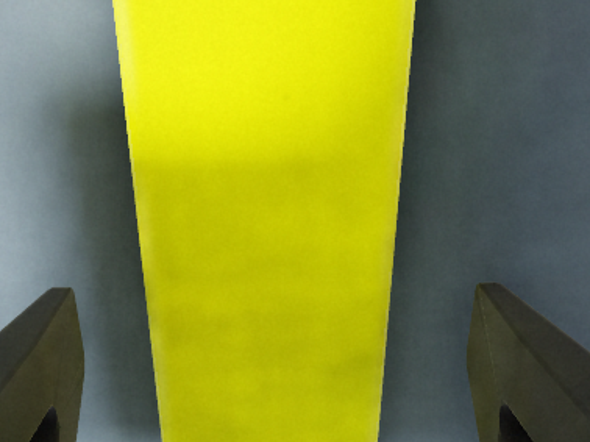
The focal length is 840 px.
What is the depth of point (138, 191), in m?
0.10
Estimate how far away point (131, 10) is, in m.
0.08
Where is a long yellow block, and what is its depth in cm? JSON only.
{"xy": [266, 46], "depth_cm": 8.5}
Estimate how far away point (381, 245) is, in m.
0.10
